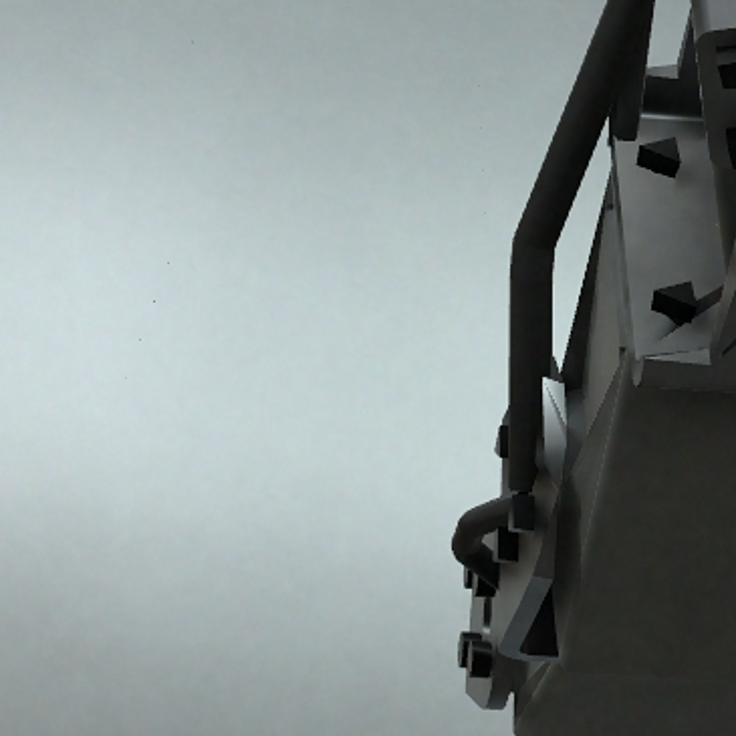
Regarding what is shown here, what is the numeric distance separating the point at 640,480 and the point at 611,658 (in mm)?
24

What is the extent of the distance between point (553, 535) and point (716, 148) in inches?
2.27

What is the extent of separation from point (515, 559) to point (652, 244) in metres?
0.039

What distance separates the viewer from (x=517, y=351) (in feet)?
1.392

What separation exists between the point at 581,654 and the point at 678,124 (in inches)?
1.97

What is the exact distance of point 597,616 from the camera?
0.426 meters

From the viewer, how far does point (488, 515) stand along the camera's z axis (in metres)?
0.434

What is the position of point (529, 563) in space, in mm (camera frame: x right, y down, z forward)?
(15, 18, 425)

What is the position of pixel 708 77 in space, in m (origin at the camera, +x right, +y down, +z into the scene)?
(0.027, -0.023, 0.370)

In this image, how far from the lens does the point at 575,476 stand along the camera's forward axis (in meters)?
0.420

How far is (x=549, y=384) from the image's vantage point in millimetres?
424

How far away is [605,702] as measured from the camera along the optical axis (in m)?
0.465

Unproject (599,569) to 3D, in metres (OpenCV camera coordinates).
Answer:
(0.021, 0.018, 0.422)

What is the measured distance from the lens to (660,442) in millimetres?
410

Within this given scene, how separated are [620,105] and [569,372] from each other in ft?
0.088

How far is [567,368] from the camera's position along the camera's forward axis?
43.0 centimetres

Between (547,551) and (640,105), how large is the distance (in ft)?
0.135

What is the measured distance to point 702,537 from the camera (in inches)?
16.50
